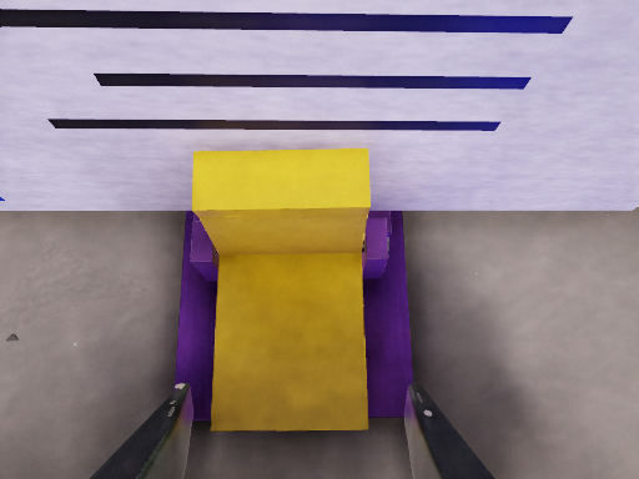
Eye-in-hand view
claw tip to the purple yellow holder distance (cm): 3.0
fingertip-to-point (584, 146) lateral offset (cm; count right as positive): 6.8
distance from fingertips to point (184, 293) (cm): 5.1
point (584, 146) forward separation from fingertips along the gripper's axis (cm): 1.8
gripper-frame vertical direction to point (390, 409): down
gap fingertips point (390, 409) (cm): 3.0
